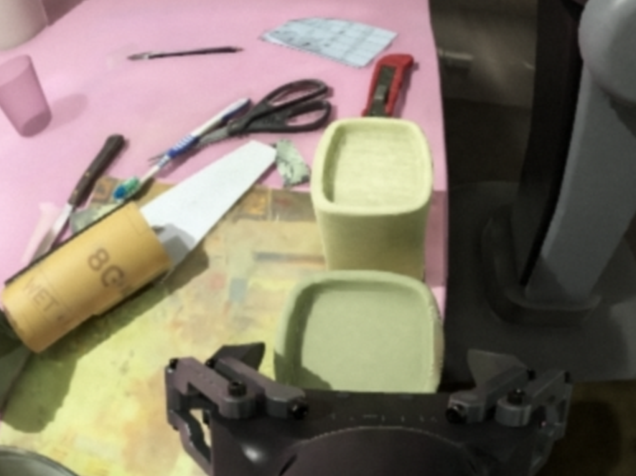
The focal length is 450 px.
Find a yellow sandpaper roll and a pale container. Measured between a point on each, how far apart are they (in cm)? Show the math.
Yellow sandpaper roll: pixel (96, 277), depth ≈ 29.6 cm
Pale container: pixel (386, 198), depth ≈ 27.8 cm
Offset in the image plane ≈ 21.0 cm
Depth offset = 29.6 - 27.8 = 1.8 cm
Straight-line distance = √(offset in the image plane² + depth offset²) = √(21.0² + 1.8²) = 21.1 cm
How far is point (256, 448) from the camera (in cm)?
10.0
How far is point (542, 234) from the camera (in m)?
0.607
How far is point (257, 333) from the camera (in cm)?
31.5
